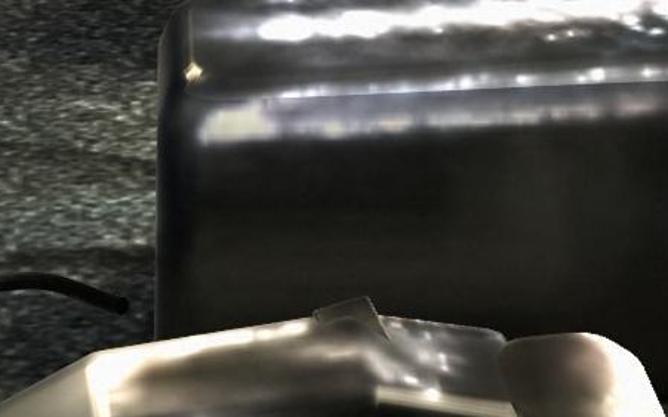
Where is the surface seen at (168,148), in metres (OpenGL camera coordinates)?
(-0.042, 0.015, -0.575)

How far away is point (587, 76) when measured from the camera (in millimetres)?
568

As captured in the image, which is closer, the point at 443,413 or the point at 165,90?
the point at 443,413

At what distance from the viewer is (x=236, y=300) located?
1.938 ft

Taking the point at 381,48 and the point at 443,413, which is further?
the point at 381,48

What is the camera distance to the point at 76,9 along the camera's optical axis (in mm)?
809

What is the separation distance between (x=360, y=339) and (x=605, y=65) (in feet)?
0.33

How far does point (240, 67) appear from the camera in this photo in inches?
22.50

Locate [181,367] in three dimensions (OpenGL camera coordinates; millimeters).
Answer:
(-35, -36, -519)

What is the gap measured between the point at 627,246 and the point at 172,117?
0.396ft

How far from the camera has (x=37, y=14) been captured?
2.644ft

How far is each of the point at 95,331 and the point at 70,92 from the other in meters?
0.14

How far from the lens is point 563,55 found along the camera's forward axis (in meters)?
0.57

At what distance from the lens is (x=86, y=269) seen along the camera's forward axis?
67.1 cm

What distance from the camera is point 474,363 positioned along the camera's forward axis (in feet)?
1.72

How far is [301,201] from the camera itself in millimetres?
577

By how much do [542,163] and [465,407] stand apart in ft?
0.29

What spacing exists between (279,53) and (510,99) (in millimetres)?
59

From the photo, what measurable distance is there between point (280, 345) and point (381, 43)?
0.10m

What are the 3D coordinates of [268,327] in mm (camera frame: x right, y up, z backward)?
(-15, -28, -528)
